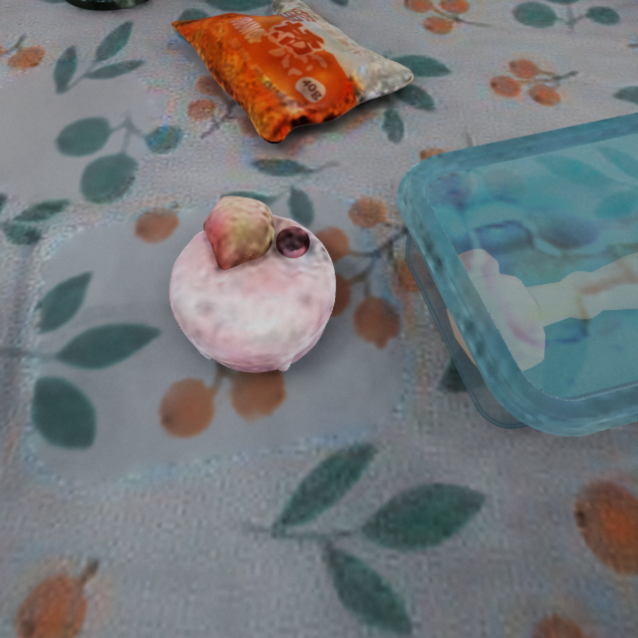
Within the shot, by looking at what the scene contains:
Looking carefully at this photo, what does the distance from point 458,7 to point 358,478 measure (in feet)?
1.071

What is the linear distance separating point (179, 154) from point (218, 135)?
2.5 cm

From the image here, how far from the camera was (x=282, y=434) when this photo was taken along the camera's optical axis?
0.163 metres

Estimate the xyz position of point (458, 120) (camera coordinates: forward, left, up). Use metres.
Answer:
(0.244, -0.082, 0.117)

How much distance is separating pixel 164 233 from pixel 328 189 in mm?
87

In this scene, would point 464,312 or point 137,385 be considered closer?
point 464,312

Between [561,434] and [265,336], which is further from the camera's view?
[265,336]

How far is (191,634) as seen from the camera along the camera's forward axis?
0.134 meters

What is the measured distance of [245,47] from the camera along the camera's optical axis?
23.5 cm

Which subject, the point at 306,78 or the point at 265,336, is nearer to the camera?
the point at 265,336

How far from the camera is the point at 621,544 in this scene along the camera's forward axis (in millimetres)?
146

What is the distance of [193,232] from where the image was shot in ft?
0.682

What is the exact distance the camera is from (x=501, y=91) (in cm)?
25.5

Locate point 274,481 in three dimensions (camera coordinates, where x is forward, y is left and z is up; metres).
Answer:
(0.155, 0.017, -0.061)

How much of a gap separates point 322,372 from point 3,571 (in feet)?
0.432

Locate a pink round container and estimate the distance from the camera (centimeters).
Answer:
[279,275], 15.9 centimeters

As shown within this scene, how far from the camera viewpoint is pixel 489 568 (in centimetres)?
14.3

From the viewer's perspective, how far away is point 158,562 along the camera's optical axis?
0.471 feet
